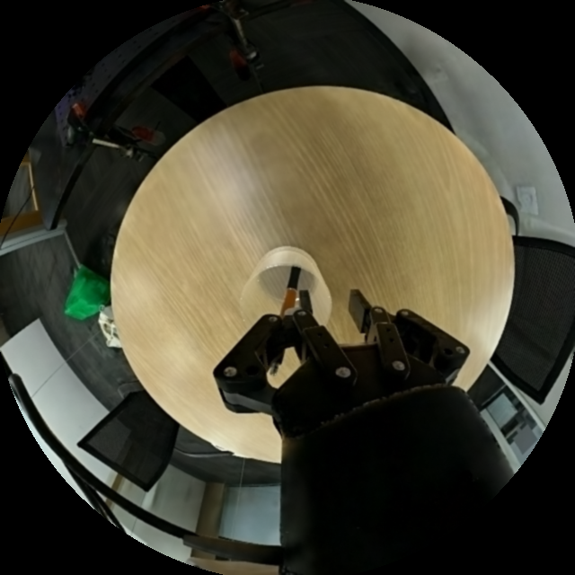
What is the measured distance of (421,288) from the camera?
0.263 m

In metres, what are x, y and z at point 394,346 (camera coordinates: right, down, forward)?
(0.052, 0.029, 0.086)

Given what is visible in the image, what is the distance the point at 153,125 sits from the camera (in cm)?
70.3

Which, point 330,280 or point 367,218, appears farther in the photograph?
point 330,280

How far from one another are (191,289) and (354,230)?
0.235 m

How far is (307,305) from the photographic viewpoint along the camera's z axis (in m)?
0.143

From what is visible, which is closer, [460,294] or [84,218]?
[460,294]

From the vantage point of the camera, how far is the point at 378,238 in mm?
239

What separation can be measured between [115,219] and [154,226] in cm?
116.3

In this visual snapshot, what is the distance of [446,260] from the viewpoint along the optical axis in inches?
9.64

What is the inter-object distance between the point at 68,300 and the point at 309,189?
1.660 meters

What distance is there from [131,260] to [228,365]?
287 mm

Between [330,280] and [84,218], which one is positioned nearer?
[330,280]

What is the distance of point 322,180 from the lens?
0.705 feet

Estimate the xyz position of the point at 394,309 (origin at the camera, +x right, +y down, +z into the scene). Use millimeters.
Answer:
(162, 33, 276)

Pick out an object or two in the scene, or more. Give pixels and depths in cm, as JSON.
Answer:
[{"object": "green bag", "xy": [88, 294], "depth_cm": 86.3}, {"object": "chair", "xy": [127, 446], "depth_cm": 48.6}]

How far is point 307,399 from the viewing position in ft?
0.229

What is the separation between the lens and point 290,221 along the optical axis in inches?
9.23
